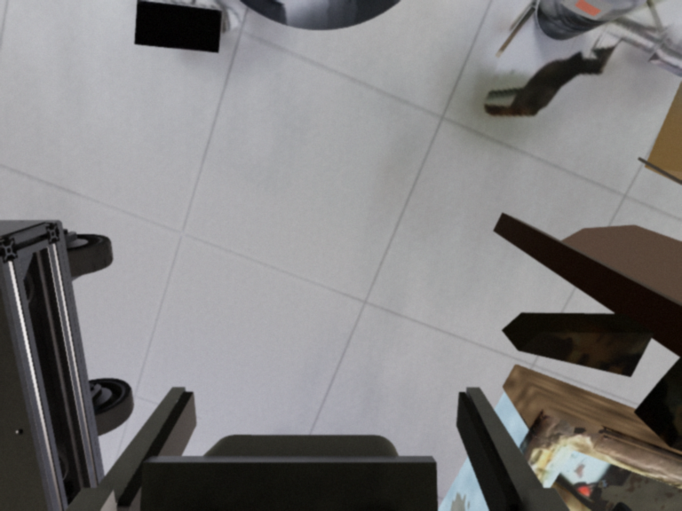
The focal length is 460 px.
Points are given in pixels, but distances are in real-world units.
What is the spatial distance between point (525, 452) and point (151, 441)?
271mm

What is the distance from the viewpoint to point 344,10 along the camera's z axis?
30.75 inches

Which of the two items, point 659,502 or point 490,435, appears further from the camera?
point 659,502

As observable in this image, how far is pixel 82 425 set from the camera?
0.71m

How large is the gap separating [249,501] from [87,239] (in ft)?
3.17

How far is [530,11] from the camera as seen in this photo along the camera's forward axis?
0.79m

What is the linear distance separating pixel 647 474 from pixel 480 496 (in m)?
0.11

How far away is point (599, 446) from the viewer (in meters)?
0.30

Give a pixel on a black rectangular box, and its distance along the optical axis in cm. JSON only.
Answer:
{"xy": [185, 25], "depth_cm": 79.2}

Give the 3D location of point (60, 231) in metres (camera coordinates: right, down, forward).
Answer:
(-0.401, -0.034, 0.658)

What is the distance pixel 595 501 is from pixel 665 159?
2.247 feet

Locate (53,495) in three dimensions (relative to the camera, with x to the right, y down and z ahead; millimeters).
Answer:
(-400, 335, 640)

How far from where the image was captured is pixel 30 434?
23.42 inches

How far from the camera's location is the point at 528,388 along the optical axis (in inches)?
12.82

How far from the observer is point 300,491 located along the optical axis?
42 millimetres

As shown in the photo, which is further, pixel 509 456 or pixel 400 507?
pixel 509 456

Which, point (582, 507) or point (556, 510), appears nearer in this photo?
point (556, 510)

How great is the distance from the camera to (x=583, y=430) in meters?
0.30
